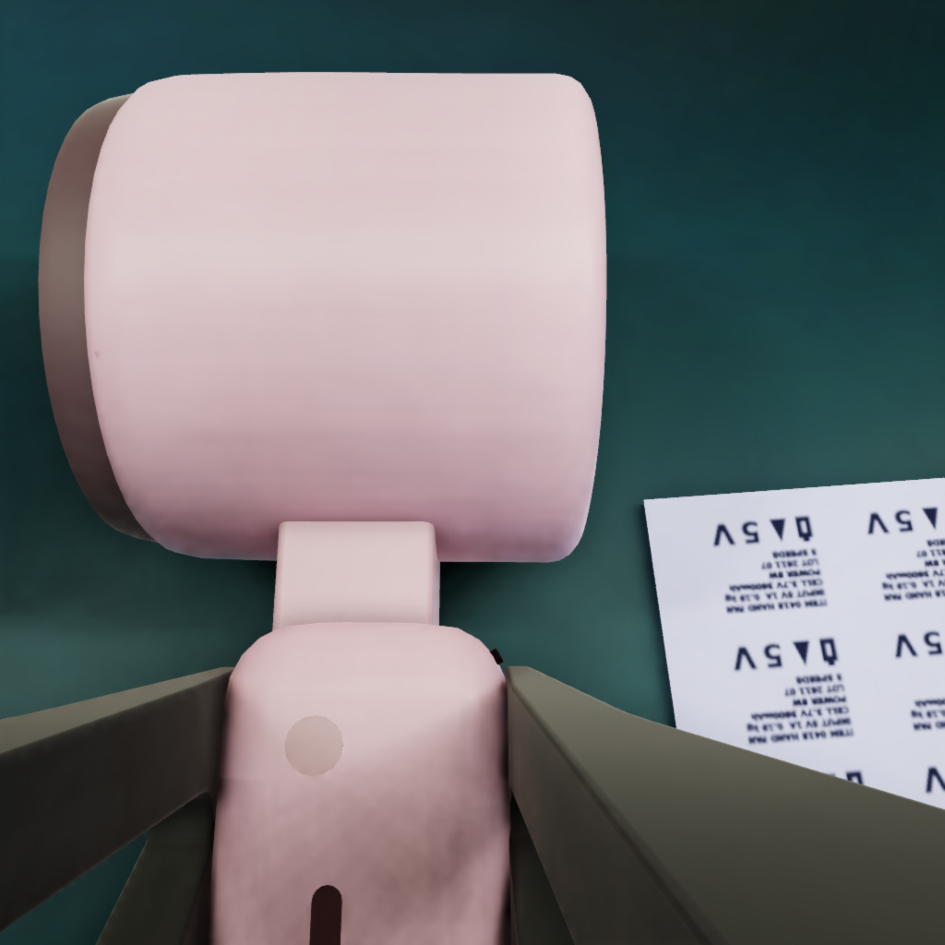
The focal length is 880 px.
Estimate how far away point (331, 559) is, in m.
0.095
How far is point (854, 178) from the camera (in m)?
0.159
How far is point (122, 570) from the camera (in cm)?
13.6
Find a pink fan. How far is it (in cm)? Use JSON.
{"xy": [394, 259], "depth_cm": 8.5}
